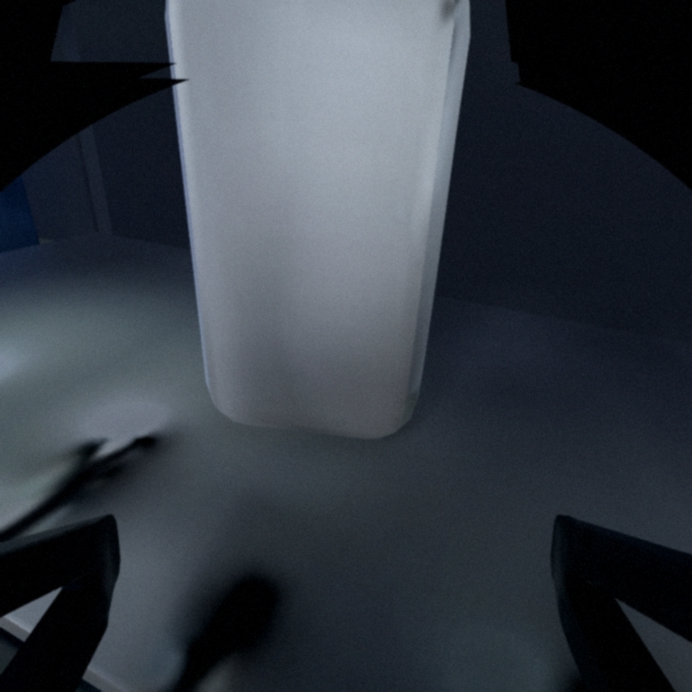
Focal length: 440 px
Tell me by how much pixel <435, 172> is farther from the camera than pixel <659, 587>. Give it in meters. 0.064 metres
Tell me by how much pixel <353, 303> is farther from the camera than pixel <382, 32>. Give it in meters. 0.034 metres
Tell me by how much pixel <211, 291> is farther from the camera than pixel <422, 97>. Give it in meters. 0.033 metres
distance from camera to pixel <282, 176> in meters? 0.127 metres
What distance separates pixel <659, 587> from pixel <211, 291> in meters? 0.135 metres
